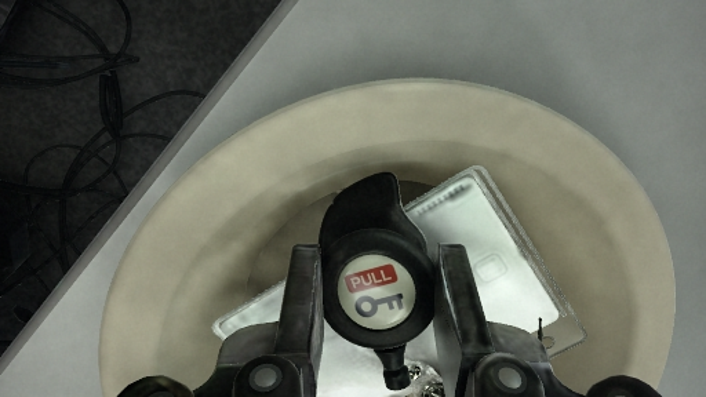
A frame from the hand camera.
What's the distance to the spot at pixel x=47, y=377 from the camera position?

170 mm

Could you work out the distance between the spot at pixel x=47, y=377 and the spot at pixel x=641, y=393?

169 mm

If I'm looking through this camera, how far away is the spot at pixel x=705, y=160?

179 mm

Tell me how far it is between the spot at pixel x=355, y=82 and the spot at pixel x=705, y=160.

123 mm

Estimate the camera's range to the spot at pixel x=355, y=82.

153 mm

Tell me the distance from the viewpoint to the spot at pixel x=193, y=66.

846 mm

Determine whether the spot at pixel x=306, y=233 or the spot at pixel x=641, y=393 is closer to the camera.

the spot at pixel x=641, y=393

Tell me the distance between the camera and the spot at pixel x=472, y=146.

125 mm

